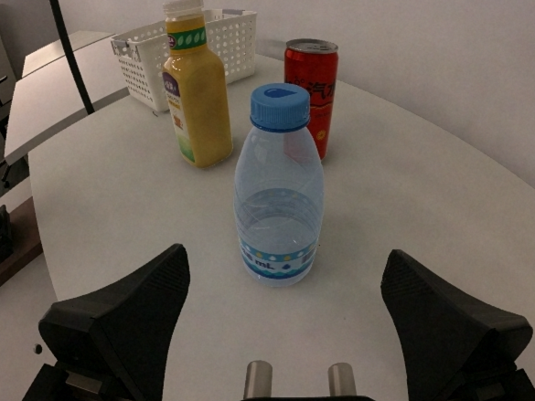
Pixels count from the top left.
The distance from the camera to the yellow drink bottle at (191, 100) comes out to 26.8 cm.
In the eye-in-hand camera, the up/down gap between the gripper's aim and the clear water bottle at (264, 186) is 2.2 cm up.
Depth aside, aligning with the yellow drink bottle at (191, 100) needs a move of 9.9 cm to the left and 6.8 cm up.
The remaining forward travel before the fingers are even with the clear water bottle at (264, 186) is 4.6 cm.
The horizontal offset in the image from the tool tip to the clear water bottle at (264, 186) is 1.3 cm to the left.
The gap from the gripper tips to point (257, 352) is around 11.7 cm.
